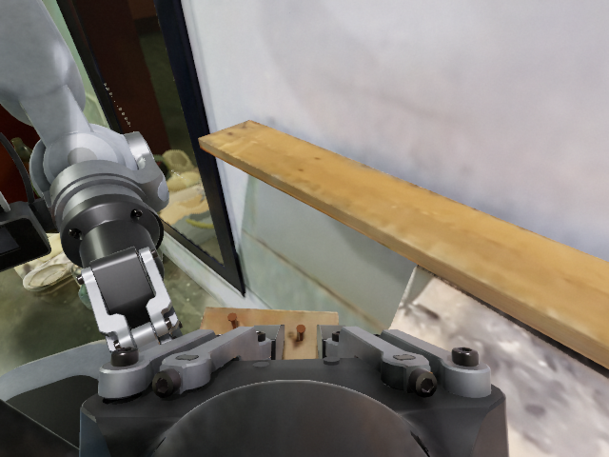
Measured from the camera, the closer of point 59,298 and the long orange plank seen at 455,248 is the long orange plank seen at 455,248.
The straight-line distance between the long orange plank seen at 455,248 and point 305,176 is 6.2 inches.
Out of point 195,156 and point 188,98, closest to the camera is point 188,98.
